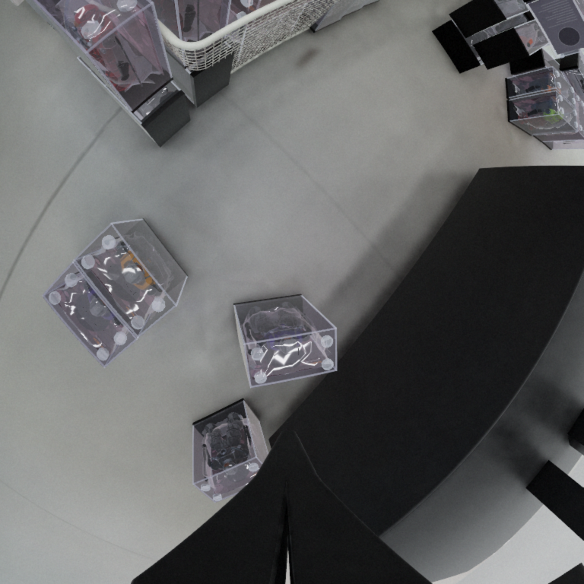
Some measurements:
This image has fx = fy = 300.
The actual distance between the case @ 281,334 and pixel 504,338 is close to 8 inches.
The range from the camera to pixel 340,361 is 14 inches.
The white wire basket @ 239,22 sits 6 inches from the camera.
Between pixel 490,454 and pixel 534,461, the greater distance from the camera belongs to pixel 534,461.
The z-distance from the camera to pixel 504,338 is 8 inches.
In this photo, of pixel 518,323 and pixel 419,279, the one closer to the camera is pixel 518,323.
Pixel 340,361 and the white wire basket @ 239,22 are 14 inches apart.
